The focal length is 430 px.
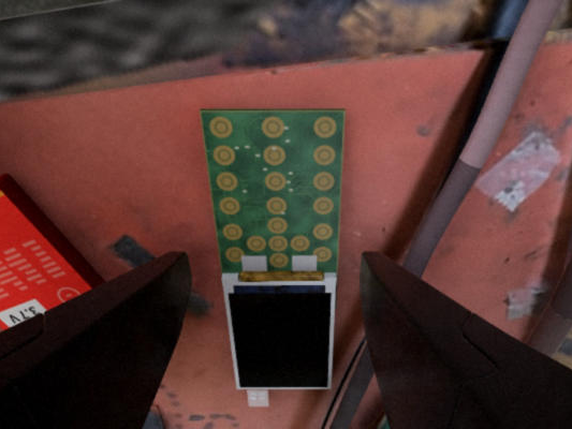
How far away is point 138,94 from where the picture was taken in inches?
3.88

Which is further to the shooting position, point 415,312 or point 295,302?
point 295,302

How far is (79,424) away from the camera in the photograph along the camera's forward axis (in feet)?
0.20

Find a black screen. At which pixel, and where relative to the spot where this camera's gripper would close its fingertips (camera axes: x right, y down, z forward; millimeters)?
[290,330], offset (4, 24, 26)

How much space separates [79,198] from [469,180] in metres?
0.10

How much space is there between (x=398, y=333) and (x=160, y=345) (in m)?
0.05

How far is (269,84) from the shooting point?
9.6 cm

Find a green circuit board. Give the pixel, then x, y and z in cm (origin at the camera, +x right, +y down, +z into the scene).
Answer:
[288,209], at (0.1, -0.1, 11.0)

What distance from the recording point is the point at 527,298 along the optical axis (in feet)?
0.41

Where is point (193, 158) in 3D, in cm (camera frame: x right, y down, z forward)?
(-2.3, -1.4, 10.6)

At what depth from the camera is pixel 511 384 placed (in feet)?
0.15

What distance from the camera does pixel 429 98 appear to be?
9.6 cm

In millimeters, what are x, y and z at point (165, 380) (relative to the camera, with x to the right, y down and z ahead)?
(-41, 57, 150)

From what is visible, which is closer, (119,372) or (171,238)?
(119,372)

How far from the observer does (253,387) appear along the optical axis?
14.4 centimetres

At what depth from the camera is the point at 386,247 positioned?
11.8cm

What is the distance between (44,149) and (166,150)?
0.03 metres

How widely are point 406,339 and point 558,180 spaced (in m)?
0.07

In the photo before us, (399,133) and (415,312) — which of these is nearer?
(415,312)
